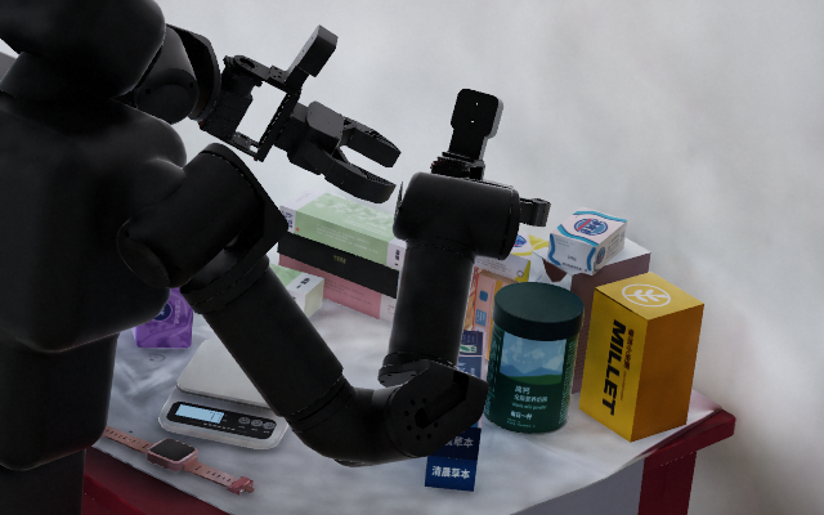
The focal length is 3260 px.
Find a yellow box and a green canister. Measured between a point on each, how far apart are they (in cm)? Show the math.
Yellow box: at (641, 370), depth ≈ 373.1 cm
Green canister: at (541, 370), depth ≈ 372.7 cm
Offset across the image ≈ 11.5 cm
Depth offset = 373.1 − 372.7 = 0.4 cm
Total distance = √(offset across the image² + depth offset²) = √(11.5² + 0.4²) = 11.5 cm
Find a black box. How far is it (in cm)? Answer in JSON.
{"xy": [325, 256], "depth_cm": 400.7}
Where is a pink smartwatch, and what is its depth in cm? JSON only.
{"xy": [177, 458], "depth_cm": 361.0}
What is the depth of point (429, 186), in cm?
344.0
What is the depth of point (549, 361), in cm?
372.3
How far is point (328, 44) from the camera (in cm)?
379.9
